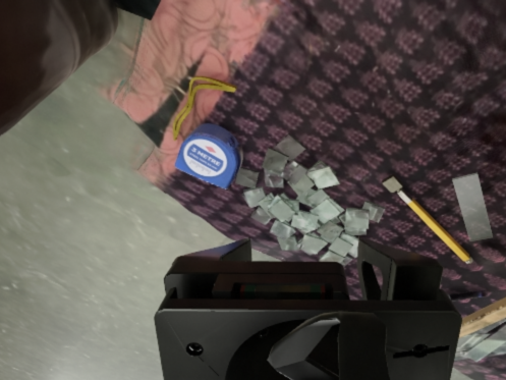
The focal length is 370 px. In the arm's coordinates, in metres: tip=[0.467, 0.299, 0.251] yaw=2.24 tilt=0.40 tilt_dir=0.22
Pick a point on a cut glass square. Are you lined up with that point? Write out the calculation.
Cut glass square: at (278, 165)
Spot straight below the gripper: (338, 91)
Gap right in the picture ≈ -0.065 m
Gap up in the picture ≈ -0.095 m
Picture right, in the arm's axes = (cos(yaw), sin(yaw)) = (cos(2.24), sin(2.24)) = (-0.620, 0.784)
Picture up, in the arm's axes = (-sin(yaw), cos(yaw)) = (-0.784, -0.620)
Move = gap right × picture right + gap up × picture up = -0.065 × (-0.620, 0.784) + (-0.095) × (-0.784, -0.620) = (0.115, 0.008) m
New position = tip + move = (0.467, 0.299) + (0.115, 0.008) = (0.582, 0.307) m
Distance to move = √(0.115² + 0.008²) = 0.115 m
Lined up (within 0.02 m)? 0.115 ≥ 0.02, so no
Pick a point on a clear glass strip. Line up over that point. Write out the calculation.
Clear glass strip: at (463, 183)
Spot straight below the gripper: (338, 91)
Gap right in the picture ≈ 0.150 m
Gap up in the picture ≈ -0.094 m
Picture right, in the arm's axes = (cos(yaw), sin(yaw)) = (cos(2.24), sin(2.24)) = (-0.620, 0.784)
Picture up, in the arm's axes = (-sin(yaw), cos(yaw)) = (-0.784, -0.620)
Move = gap right × picture right + gap up × picture up = 0.150 × (-0.620, 0.784) + (-0.094) × (-0.784, -0.620) = (-0.019, 0.176) m
New position = tip + move = (0.467, 0.299) + (-0.019, 0.176) = (0.448, 0.475) m
Distance to move = √((-0.019)² + 0.176²) = 0.177 m
Lined up to begin with (within 0.02 m)? 0.177 ≥ 0.02, so no
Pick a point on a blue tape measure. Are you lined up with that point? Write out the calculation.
Blue tape measure: at (222, 154)
Spot straight below the gripper: (338, 91)
Gap right in the picture ≈ -0.124 m
Gap up in the picture ≈ -0.070 m
Picture right, in the arm's axes = (cos(yaw), sin(yaw)) = (cos(2.24), sin(2.24)) = (-0.620, 0.784)
Picture up, in the arm's axes = (-sin(yaw), cos(yaw)) = (-0.784, -0.620)
Move = gap right × picture right + gap up × picture up = -0.124 × (-0.620, 0.784) + (-0.070) × (-0.784, -0.620) = (0.132, -0.054) m
New position = tip + move = (0.467, 0.299) + (0.132, -0.054) = (0.599, 0.245) m
Distance to move = √(0.132² + (-0.054)²) = 0.143 m
Lined up (within 0.02 m)? 0.143 ≥ 0.02, so no
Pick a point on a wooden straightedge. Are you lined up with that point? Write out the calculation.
Wooden straightedge: at (487, 317)
Spot straight below the gripper: (338, 91)
Gap right in the picture ≈ 0.206 m
Gap up in the picture ≈ -0.236 m
Picture right, in the arm's axes = (cos(yaw), sin(yaw)) = (cos(2.24), sin(2.24)) = (-0.620, 0.784)
Picture up, in the arm's axes = (-sin(yaw), cos(yaw)) = (-0.784, -0.620)
Move = gap right × picture right + gap up × picture up = 0.206 × (-0.620, 0.784) + (-0.236) × (-0.784, -0.620) = (0.057, 0.308) m
New position = tip + move = (0.467, 0.299) + (0.057, 0.308) = (0.524, 0.607) m
Distance to move = √(0.057² + 0.308²) = 0.313 m
Lined up (within 0.02 m)? 0.313 ≥ 0.02, so no
